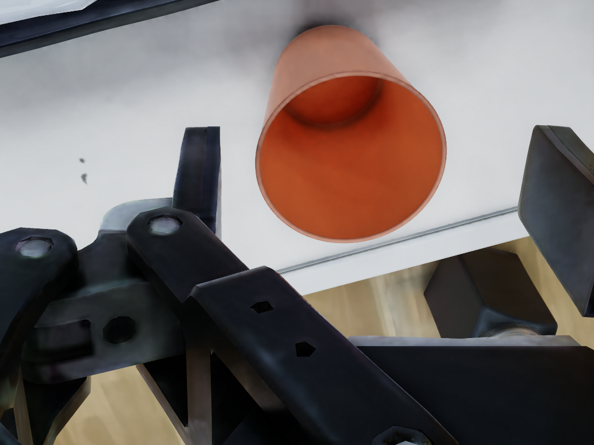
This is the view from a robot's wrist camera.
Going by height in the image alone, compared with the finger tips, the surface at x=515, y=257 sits lower.
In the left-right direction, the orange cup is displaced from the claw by 3 mm left.
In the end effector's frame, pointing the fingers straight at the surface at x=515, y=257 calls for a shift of 103 mm right and 130 mm down.
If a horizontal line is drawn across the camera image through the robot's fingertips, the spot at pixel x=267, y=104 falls above it.
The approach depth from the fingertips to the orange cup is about 49 mm.
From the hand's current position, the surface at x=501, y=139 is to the right.
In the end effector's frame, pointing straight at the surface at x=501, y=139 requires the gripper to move down.
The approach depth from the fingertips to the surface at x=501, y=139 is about 50 mm.
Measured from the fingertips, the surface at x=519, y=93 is 71 mm away.
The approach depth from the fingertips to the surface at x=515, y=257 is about 159 mm.
